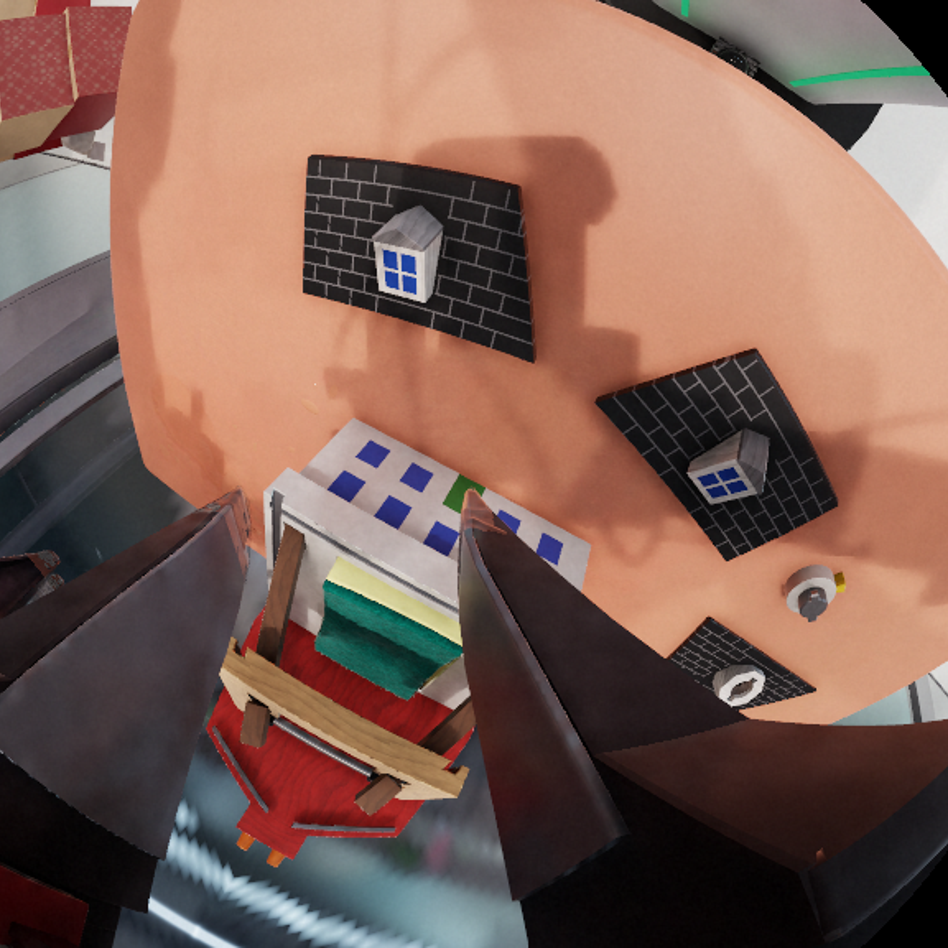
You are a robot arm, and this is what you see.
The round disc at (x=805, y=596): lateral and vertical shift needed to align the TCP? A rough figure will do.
right 22 cm and down 9 cm

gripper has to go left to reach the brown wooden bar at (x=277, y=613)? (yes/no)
yes

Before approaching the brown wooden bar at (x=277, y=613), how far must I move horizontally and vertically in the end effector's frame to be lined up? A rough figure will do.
left 5 cm and down 9 cm

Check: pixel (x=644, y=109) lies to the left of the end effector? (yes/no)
no

